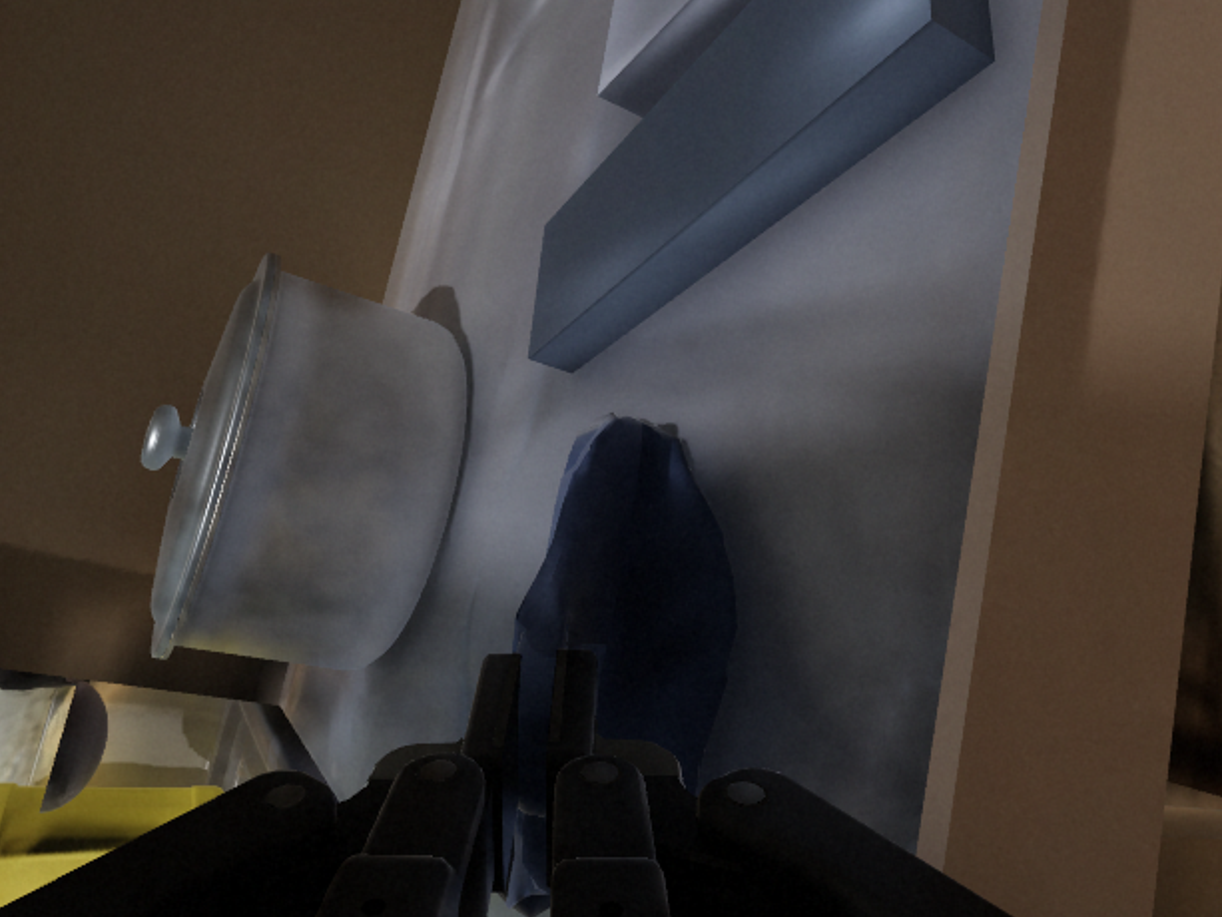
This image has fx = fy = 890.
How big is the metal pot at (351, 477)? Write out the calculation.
True size ≈ 15.2 cm
Edge pixels: (283, 661), (384, 305)
Size in pixels = √((384 − 283)² + (661 − 305)²) = 370 px
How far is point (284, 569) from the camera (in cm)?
32.7
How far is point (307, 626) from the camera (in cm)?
34.6
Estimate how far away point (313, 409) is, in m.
0.326
